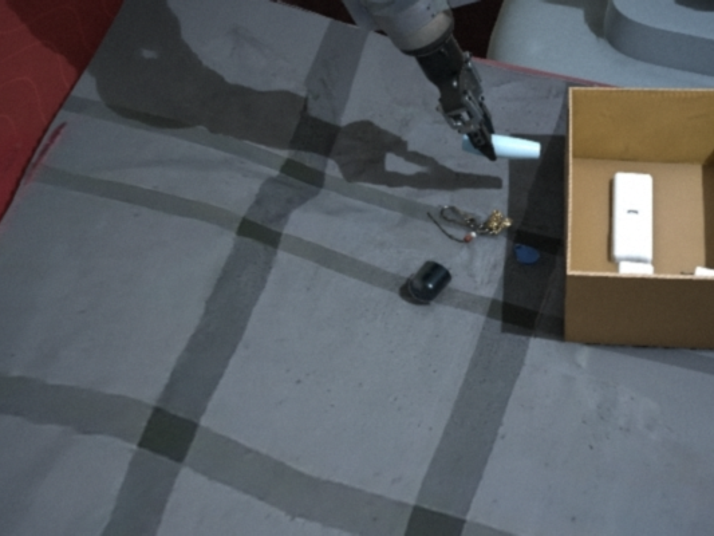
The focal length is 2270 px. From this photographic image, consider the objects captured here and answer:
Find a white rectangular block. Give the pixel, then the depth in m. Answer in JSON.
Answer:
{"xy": [634, 216], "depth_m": 2.635}

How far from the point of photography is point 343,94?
2771mm

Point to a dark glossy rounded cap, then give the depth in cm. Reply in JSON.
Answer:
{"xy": [429, 286], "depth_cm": 254.3}

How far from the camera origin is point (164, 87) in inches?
108.45

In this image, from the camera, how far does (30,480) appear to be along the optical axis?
2347mm

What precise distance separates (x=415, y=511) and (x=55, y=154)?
25.38 inches

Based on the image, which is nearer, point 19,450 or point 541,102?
point 19,450

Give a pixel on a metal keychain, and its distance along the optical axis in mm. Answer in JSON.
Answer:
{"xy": [493, 221], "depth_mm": 2639}

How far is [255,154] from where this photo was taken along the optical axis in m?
2.684

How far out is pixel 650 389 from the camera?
248.7 centimetres

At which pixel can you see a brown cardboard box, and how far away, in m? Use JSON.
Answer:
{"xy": [713, 169], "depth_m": 2.708}

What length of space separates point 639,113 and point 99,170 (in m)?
0.635

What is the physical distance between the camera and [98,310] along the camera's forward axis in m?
2.508

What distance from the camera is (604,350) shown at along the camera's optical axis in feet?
8.281

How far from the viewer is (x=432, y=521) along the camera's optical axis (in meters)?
2.355

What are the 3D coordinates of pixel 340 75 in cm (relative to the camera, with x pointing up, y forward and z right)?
(23.6, 279.1, -2.0)

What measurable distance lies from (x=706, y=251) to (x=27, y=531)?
2.786 feet

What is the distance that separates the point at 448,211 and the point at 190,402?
1.388 ft

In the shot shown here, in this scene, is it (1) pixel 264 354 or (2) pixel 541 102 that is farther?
(2) pixel 541 102

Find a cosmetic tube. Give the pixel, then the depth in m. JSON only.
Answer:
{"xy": [508, 150], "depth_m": 2.613}

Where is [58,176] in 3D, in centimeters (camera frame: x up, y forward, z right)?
(10.7, 264.8, -34.7)

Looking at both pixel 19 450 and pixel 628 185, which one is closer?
pixel 19 450
